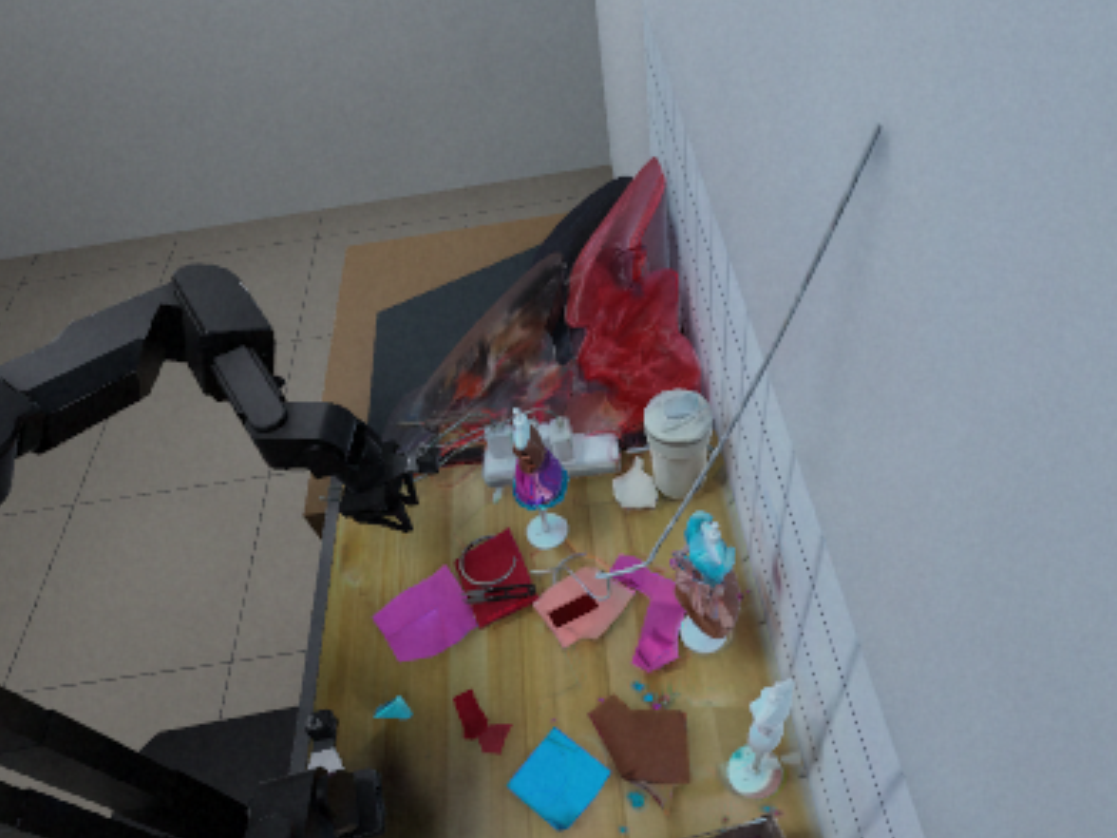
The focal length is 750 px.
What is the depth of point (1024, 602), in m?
0.332
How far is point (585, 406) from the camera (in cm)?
124.6
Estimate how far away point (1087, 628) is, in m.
0.288
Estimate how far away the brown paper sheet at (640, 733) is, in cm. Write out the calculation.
Physical span ≈ 14.2 cm
Edge pixels: (603, 701), (691, 778)
Span in pixels = √((691 − 603)² + (778 − 701)²) = 117 px
Depth = focal length × physical span ÷ span in pixels = 750 × 14.2 ÷ 117 = 91.0 cm
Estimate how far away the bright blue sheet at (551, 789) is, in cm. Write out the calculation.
Physical span ≈ 9.3 cm
Edge pixels: (533, 812), (584, 749)
Span in pixels = √((584 − 533)² + (812 − 749)²) = 81 px
Depth = focal length × physical span ÷ span in pixels = 750 × 9.3 ÷ 81 = 86.1 cm
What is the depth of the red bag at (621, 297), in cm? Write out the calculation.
Physical span ≈ 20.2 cm
Edge pixels: (564, 309), (678, 287)
Span in pixels = √((678 − 564)² + (309 − 287)²) = 116 px
Depth = focal length × physical span ÷ span in pixels = 750 × 20.2 ÷ 116 = 130.6 cm
